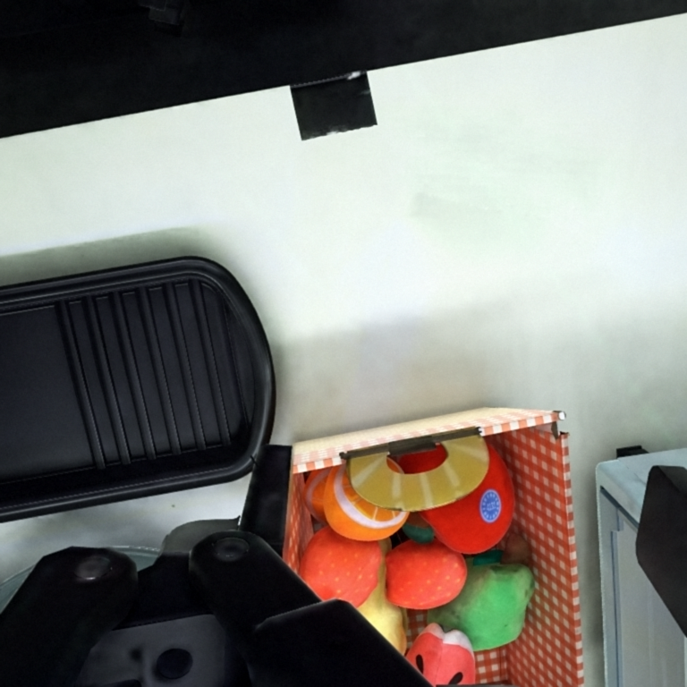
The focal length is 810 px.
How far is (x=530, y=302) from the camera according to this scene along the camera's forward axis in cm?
56.0

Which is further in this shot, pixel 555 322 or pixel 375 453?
pixel 555 322

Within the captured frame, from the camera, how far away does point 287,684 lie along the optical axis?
0.292 ft

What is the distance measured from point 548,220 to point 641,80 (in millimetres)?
107

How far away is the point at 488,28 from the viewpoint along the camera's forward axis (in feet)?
4.14

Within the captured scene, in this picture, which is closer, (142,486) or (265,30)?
(142,486)

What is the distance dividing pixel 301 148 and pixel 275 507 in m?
0.42

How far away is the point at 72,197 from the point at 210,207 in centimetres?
8.7

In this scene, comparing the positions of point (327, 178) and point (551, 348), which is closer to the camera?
point (327, 178)

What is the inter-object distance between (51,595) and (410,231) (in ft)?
1.50

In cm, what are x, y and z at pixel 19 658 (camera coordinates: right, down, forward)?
(-3.6, 3.5, 9.1)

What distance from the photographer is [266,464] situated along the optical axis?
148 millimetres

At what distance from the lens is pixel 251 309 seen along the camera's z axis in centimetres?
51.4

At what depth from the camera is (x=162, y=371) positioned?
54.4 cm

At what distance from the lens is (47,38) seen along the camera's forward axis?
1.21 metres

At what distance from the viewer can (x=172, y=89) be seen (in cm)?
124.1

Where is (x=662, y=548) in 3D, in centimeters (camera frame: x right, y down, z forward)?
(6.0, 3.9, 15.3)
